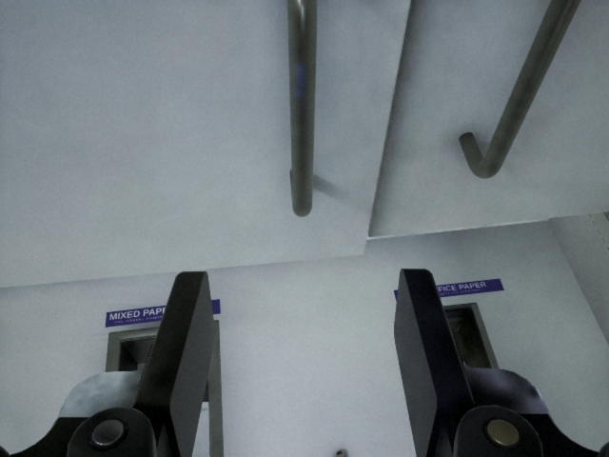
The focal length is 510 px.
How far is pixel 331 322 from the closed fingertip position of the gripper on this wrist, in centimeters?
67.4

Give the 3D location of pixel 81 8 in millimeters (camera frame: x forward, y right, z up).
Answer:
(153, -67, 66)

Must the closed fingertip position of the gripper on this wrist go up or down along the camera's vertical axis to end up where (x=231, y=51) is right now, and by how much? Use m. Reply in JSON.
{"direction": "up", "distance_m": 0.075}

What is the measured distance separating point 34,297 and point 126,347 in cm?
17.1

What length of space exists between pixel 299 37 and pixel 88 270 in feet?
0.631

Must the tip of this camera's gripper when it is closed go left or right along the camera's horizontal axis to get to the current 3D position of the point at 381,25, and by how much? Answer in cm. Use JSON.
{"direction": "right", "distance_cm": 2.5}

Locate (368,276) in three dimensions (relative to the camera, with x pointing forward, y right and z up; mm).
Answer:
(827, 104, -78)

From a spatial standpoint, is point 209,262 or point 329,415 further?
point 329,415

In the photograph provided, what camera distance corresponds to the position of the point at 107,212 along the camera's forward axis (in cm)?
23.4

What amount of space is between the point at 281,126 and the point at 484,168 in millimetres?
86

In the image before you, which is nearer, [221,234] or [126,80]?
[126,80]

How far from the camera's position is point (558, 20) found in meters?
0.154

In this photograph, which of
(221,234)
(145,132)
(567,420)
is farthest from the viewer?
(567,420)

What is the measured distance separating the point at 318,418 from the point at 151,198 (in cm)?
55.2

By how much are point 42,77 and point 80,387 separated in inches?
4.89

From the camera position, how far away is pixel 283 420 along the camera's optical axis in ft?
2.292

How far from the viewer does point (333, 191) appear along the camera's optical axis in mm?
239

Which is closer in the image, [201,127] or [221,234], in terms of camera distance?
[201,127]

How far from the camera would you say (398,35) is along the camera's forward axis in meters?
0.173

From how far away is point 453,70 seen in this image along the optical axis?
202 mm

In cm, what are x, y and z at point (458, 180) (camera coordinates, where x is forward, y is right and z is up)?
(26.2, 7.9, 2.5)

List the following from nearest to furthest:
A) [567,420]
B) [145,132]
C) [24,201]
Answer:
[145,132] < [24,201] < [567,420]

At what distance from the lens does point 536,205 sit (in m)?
0.290

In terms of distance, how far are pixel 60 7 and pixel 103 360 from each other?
684mm

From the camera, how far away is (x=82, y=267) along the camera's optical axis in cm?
26.9

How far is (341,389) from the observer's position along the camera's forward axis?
723 mm

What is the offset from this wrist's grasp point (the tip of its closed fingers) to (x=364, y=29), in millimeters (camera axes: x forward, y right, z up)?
(48, 20, 82)
